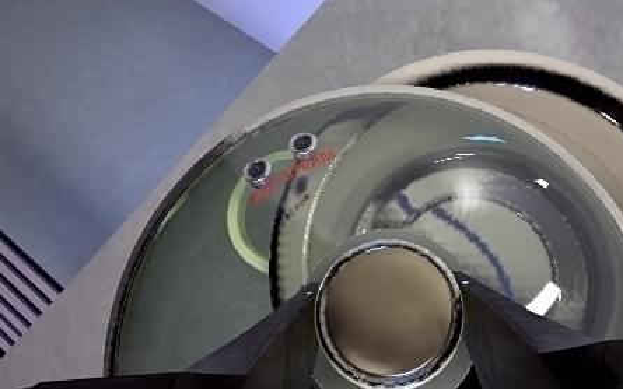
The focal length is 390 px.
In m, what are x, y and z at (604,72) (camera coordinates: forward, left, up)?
(0.340, -0.291, 0.121)

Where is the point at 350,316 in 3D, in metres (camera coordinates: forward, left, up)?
(0.111, -0.013, -0.037)

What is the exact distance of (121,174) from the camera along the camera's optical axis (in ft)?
4.40

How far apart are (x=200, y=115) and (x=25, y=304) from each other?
702 millimetres

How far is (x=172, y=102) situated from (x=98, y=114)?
23.4cm

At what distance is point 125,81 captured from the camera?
145.5 cm

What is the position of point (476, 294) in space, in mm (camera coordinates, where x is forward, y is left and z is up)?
(101, -48, -29)

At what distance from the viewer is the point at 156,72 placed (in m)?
1.45

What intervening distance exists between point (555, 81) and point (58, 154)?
149.0cm

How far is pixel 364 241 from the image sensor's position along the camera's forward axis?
0.488 feet

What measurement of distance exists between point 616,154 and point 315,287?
0.21 m

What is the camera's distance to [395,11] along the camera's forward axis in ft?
1.35

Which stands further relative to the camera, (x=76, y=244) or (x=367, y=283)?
(x=76, y=244)

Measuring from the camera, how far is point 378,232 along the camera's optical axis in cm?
14.9

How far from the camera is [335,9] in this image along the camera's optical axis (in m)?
0.43

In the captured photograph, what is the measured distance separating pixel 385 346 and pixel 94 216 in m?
1.36

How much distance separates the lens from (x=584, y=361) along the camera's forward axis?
0.182 feet

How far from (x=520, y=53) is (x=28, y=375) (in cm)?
44.5

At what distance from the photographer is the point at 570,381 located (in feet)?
0.20
